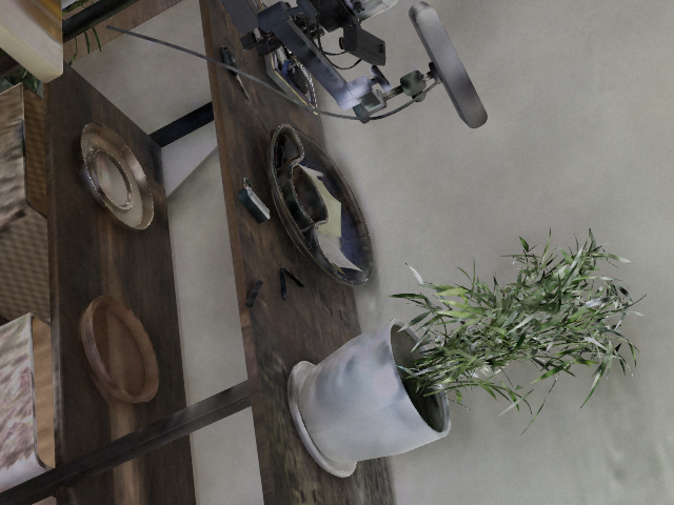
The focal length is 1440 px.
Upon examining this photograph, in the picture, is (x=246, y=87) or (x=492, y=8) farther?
(x=492, y=8)

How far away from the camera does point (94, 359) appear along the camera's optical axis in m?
2.152

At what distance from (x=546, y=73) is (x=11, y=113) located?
0.910 meters

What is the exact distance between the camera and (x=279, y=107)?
93.81 inches

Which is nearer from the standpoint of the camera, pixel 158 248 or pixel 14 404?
pixel 14 404

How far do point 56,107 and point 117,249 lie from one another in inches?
10.35

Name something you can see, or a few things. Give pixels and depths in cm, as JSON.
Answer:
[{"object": "brown saucer", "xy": [123, 337], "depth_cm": 227.8}, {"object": "small rectangular block", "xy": [255, 202], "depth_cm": 205.5}, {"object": "metal dish", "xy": [110, 157], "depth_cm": 250.9}, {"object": "large dark bowl", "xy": [314, 215], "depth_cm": 221.4}, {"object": "white round container", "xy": [339, 471], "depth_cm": 193.6}, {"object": "potted plant", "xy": [380, 375], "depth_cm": 184.4}]

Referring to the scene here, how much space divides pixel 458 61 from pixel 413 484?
0.660 meters

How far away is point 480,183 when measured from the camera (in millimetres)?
2313

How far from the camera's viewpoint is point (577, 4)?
7.839ft

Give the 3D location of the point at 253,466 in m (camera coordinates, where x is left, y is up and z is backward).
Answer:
(0.132, -0.339, -2.274)

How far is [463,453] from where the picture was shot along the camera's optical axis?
208.8 centimetres

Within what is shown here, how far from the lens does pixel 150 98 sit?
9.333ft

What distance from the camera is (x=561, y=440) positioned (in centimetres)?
201.7

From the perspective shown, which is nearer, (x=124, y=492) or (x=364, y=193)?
(x=124, y=492)

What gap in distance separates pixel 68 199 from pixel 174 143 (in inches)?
17.72

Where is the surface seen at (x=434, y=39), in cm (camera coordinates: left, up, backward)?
(-12.0, 26.3, -177.6)

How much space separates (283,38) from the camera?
1652 millimetres
